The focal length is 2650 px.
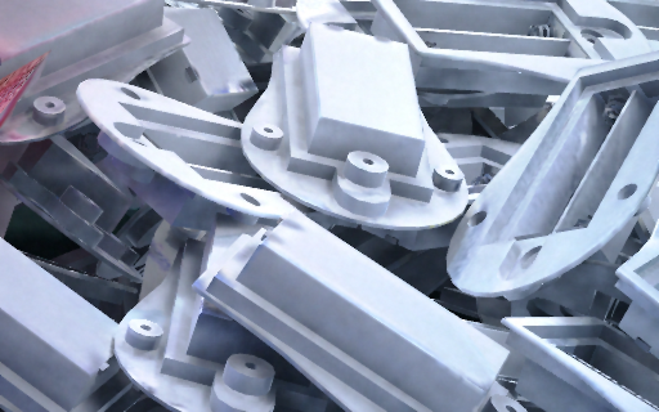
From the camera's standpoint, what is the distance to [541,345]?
551 mm

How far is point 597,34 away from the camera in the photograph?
710 millimetres

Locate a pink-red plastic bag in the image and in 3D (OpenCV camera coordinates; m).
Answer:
(18, 84), at (-0.070, -0.027, 0.598)

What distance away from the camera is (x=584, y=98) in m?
0.638

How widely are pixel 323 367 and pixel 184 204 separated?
7.3 centimetres

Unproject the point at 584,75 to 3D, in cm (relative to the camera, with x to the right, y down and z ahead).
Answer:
(6.2, -3.2, 64.0)

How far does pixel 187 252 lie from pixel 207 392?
0.057 m

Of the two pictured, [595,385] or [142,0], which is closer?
[595,385]

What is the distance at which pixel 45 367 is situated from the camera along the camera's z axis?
20.98 inches

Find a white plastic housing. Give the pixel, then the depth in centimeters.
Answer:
[573,151], 62.9 centimeters

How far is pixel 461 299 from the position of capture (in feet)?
2.318

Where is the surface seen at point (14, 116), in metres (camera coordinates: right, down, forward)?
(-0.071, -0.020, 0.601)

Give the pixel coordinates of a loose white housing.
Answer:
(340, 137)

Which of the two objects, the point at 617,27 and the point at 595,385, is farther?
the point at 617,27

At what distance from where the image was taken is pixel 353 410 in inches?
20.42

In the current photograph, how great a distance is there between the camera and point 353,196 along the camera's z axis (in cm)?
59.6

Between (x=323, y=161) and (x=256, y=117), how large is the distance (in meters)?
0.027

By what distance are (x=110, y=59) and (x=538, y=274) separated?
4.58 inches

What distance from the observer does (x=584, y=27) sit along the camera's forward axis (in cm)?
71.0

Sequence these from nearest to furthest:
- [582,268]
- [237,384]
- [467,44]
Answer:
[237,384] < [582,268] < [467,44]
